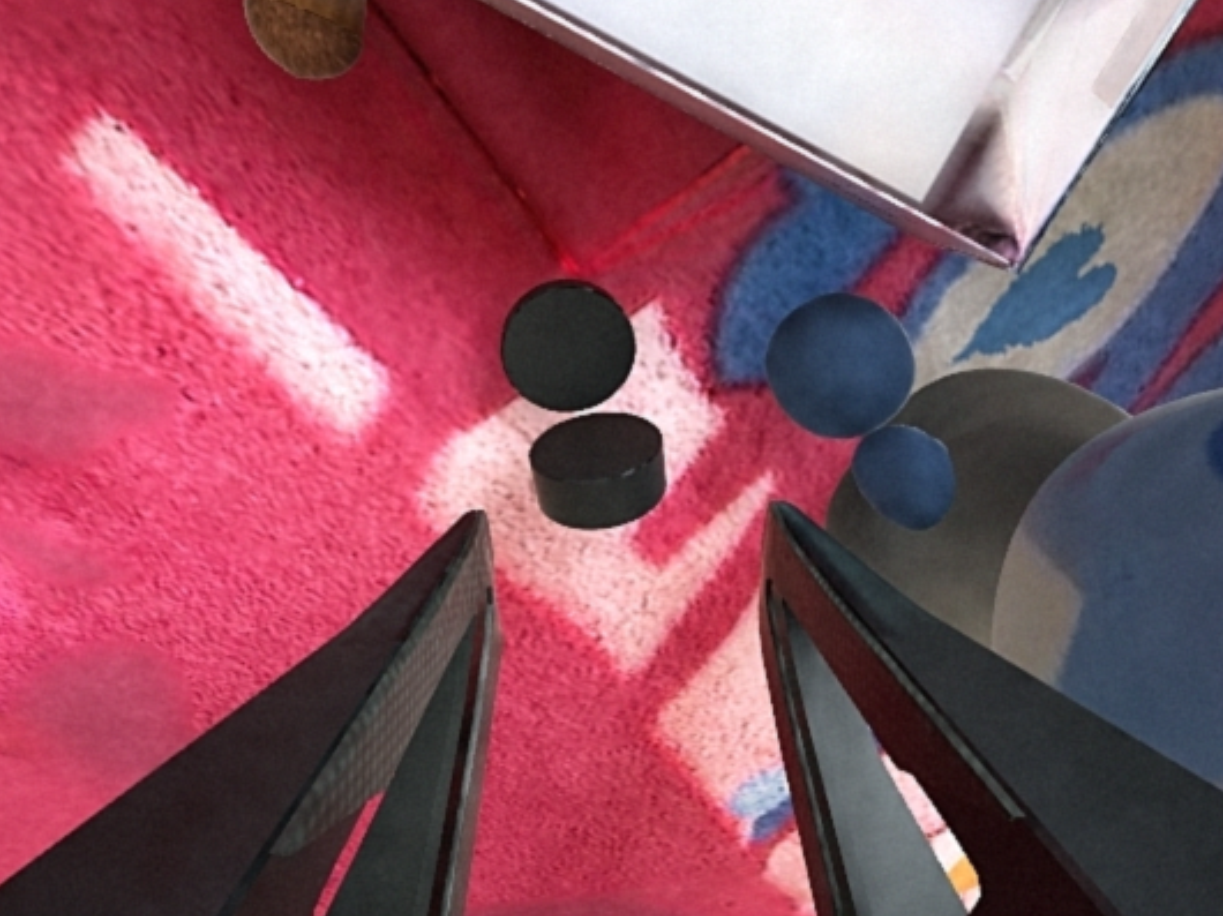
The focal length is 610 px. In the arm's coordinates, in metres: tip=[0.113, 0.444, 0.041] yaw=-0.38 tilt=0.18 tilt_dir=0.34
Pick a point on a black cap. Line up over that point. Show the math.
Black cap: at (596, 455)
Where the gripper would land: (588, 408)
Offset right in the picture ≈ 0.000 m
Offset up in the picture ≈ -0.005 m
Picture right, in the arm's axes = (cos(yaw), sin(yaw)) = (cos(-0.38), sin(-0.38)) = (0.929, -0.371)
Picture up, in the arm's axes = (-sin(yaw), cos(yaw)) = (0.371, 0.929)
Move = offset right × picture right + offset up × picture up = 0.000 × (0.929, -0.371) + (-0.005) × (0.371, 0.929) = (-0.002, -0.005) m
Goal = tip + move = (0.113, 0.444) + (-0.002, -0.005) = (0.111, 0.439) m
Length of the move = √((-0.002)² + (-0.005)²) = 0.005 m
Lined up already (within 0.02 m)? 0.005 < 0.02, so yes
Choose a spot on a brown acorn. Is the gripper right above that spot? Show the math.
Brown acorn: at (291, 19)
Where the gripper would land: (588, 408)
Offset right in the picture ≈ -0.047 m
Offset up in the picture ≈ 0.079 m
Picture right, in the arm's axes = (cos(yaw), sin(yaw)) = (cos(-0.38), sin(-0.38)) = (0.929, -0.371)
Picture up, in the arm's axes = (-sin(yaw), cos(yaw)) = (0.371, 0.929)
Move = offset right × picture right + offset up × picture up = -0.047 × (0.929, -0.371) + 0.079 × (0.371, 0.929) = (-0.014, 0.091) m
Goal = tip + move = (0.113, 0.444) + (-0.014, 0.091) = (0.099, 0.535) m
Length of the move = √((-0.014)² + 0.091²) = 0.092 m
Lined up (within 0.02 m)? 0.092 ≥ 0.02, so no
